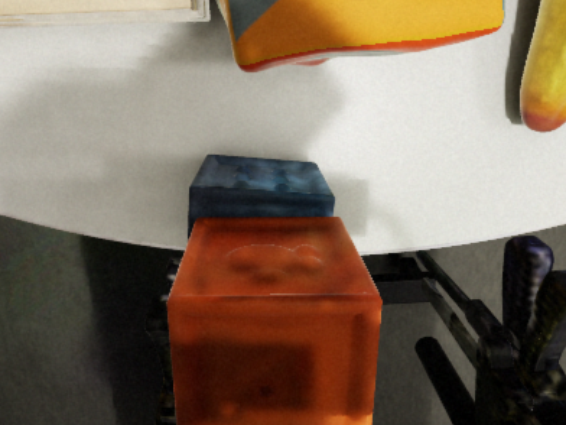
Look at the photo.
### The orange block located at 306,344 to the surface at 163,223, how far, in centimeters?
12.2 centimeters

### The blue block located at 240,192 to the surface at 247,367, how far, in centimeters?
6.1 centimeters

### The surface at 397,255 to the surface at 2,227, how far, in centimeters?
96.4 centimeters

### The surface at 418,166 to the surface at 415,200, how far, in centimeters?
1.7 centimeters

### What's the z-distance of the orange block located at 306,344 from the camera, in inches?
4.6 inches

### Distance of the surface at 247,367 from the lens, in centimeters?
11.7 centimeters

